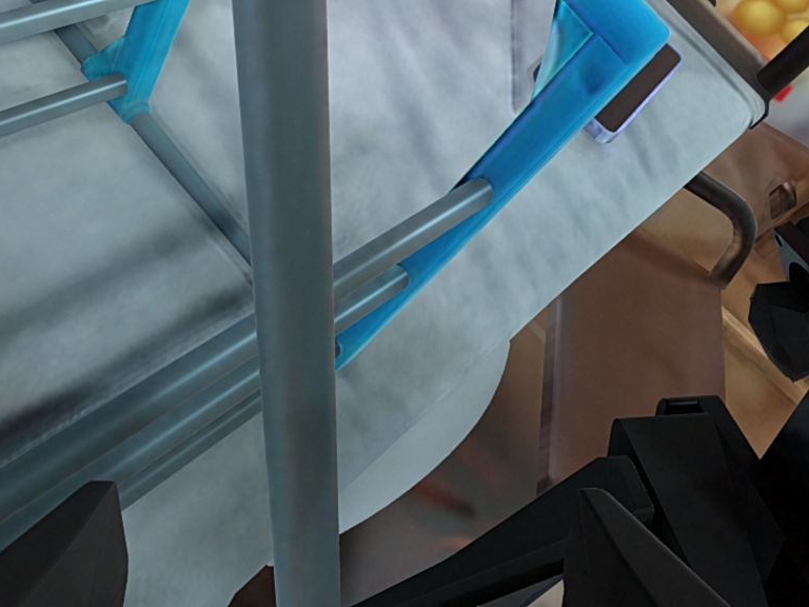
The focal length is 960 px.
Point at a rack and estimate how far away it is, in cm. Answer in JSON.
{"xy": [309, 571], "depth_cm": 17.6}
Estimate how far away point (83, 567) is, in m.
0.094
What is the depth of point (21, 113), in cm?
46.6
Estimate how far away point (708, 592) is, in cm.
8.2
